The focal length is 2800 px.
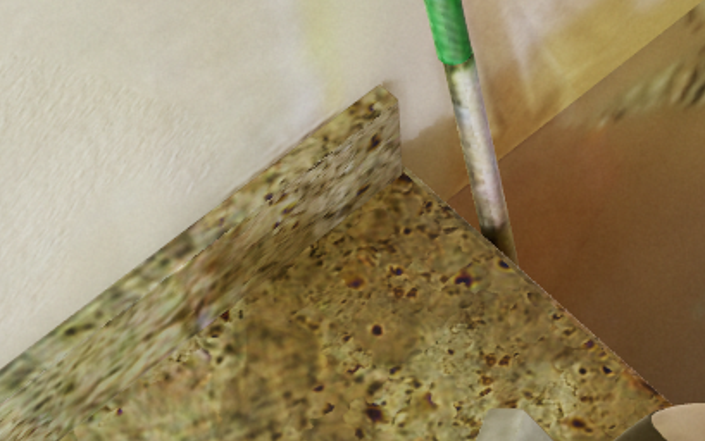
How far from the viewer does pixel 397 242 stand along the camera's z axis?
64.81 inches

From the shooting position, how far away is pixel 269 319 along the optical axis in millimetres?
1621

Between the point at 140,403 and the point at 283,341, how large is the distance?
9.0cm

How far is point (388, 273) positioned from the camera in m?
1.635

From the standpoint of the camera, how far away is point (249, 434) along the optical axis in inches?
62.23

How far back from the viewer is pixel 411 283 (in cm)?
163.0

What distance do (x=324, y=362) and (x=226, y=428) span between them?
0.069m

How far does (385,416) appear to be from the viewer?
1583mm

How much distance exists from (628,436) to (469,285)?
48.0 cm

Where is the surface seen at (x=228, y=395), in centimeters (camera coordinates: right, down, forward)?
(-7.1, 10.0, 159.5)

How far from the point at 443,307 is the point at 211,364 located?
0.454 feet

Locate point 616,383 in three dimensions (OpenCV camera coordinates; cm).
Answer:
(14.9, 9.2, 158.8)

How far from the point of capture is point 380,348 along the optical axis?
1.607 metres

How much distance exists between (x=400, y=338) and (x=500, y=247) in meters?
0.096

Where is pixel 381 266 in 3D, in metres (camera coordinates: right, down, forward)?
(0.017, 0.027, 1.638)

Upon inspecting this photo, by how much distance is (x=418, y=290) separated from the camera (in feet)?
5.339

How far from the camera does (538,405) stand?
1.582 meters

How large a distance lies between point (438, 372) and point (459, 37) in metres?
0.200
